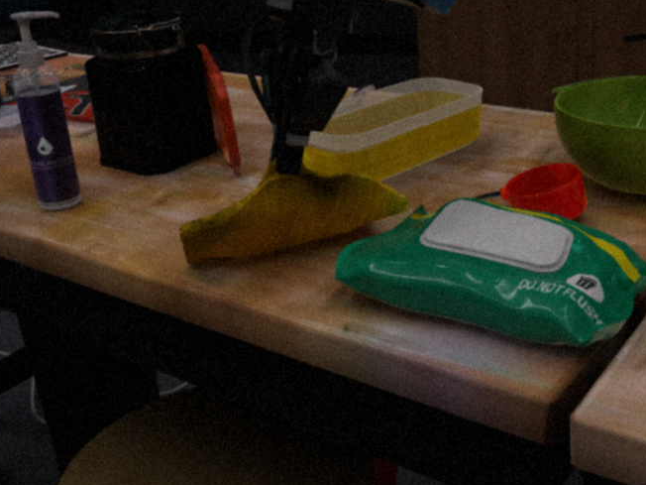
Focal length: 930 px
Looking at this photo, what's the depth of pixel <179, 331> (centimetres)? Tell me briefly. -> The camera is 88.5 centimetres from pixel <179, 331>.
Which object, the black canister at <156, 135> or the yellow cloth at <224, 236>, has more distance to the camera? Tell me briefly. -> That would be the black canister.
Pixel <197, 94> and pixel <432, 350>: which of them is farther from the lens? Tell me briefly. -> The more distant is pixel <197, 94>.
Check if pixel <6, 237> is closer to camera than pixel <492, 310>. True or false? -> false
Tell me which of the pump bottle at <36, 119> and pixel <543, 208> sits nearer to the lens. Tell me briefly. -> Pixel <543, 208> sits closer.
For this image, determine the depth of pixel <135, 55>. Answer in centimetres. Tell me briefly. -> Close to 107.8 centimetres.
